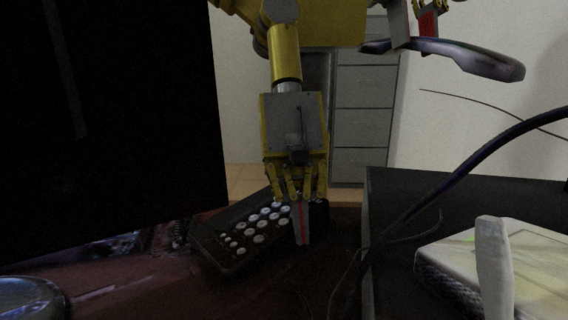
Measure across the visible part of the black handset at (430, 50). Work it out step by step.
Physical size ≈ 17.9 cm
Edges: (374, 39), (525, 70)
Size in pixels = √((525 - 374)² + (70 - 39)²) = 154 px
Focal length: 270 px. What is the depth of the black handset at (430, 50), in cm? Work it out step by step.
Distance from the camera = focal length × physical size / size in pixels = 270 × 17.9 / 154 = 31.4 cm
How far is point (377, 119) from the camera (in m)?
2.099
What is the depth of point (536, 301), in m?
0.150
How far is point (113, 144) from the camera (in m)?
0.284
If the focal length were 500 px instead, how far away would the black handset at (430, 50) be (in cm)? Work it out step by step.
Distance from the camera = focal length × physical size / size in pixels = 500 × 17.9 / 154 = 58.1 cm
